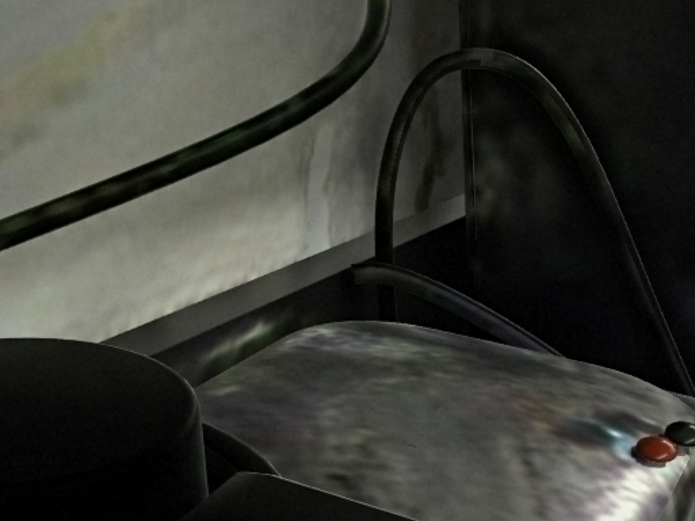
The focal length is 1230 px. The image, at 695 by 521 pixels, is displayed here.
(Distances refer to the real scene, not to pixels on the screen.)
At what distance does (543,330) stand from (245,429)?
22.9 centimetres

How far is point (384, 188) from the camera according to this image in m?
0.509

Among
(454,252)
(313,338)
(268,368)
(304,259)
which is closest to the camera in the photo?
(268,368)

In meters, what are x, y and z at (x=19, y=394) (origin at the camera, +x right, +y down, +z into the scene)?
(-0.047, 0.019, 0.173)

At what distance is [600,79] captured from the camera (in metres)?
0.526

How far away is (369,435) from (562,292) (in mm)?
213

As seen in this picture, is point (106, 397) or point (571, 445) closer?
point (106, 397)

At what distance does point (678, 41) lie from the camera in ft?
1.685

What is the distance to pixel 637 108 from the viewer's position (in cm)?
52.4

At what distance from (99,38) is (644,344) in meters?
0.274

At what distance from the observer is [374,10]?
0.338 metres

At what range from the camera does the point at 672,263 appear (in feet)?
1.735

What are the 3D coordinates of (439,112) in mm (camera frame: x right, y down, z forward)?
(47, -76, 641)

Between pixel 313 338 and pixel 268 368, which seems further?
pixel 313 338

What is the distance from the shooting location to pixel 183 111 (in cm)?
44.3

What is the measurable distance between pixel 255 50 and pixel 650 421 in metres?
0.203

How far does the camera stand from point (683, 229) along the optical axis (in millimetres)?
525

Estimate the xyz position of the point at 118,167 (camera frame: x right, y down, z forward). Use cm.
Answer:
(-7.8, -3.2, 41.6)

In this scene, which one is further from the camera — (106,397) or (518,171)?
(518,171)

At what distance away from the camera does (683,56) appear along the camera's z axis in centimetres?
51.4

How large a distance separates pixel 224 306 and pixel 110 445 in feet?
1.016

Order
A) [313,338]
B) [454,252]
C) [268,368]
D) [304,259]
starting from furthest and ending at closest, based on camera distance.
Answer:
[454,252] → [304,259] → [313,338] → [268,368]

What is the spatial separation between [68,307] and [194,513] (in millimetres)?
257
